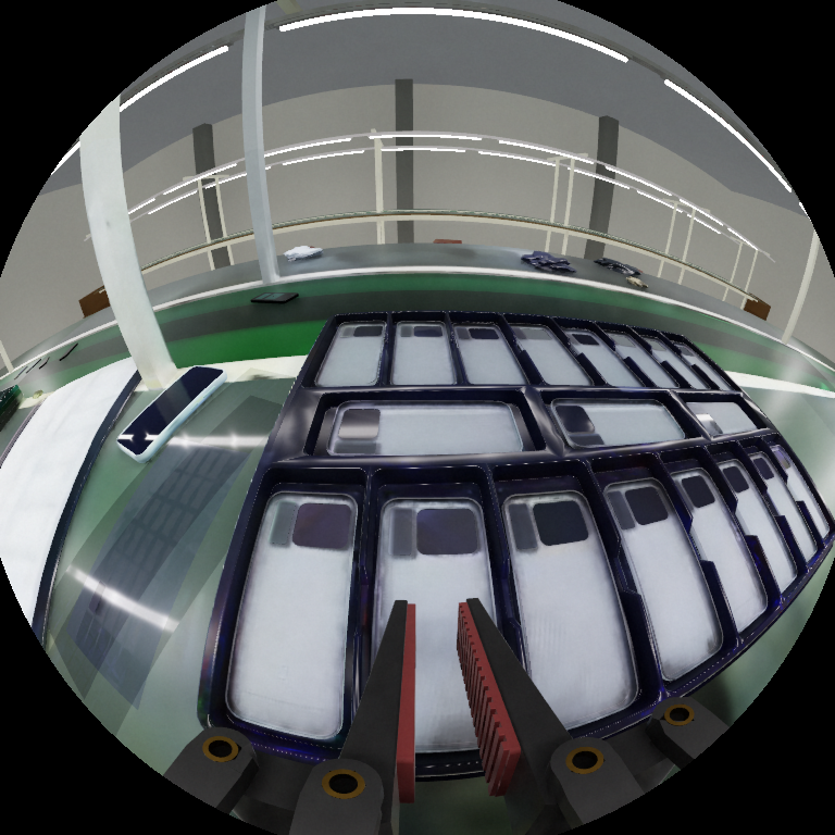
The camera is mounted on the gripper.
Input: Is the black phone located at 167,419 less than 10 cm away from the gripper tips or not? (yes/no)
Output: No.
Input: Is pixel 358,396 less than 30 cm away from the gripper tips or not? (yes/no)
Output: Yes.
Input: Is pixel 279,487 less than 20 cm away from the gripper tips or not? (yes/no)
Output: Yes.
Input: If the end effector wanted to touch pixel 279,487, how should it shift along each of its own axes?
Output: Left: 9.3 cm, up: 4.5 cm and forward: 7.5 cm.
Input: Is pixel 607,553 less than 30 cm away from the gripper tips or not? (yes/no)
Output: Yes.
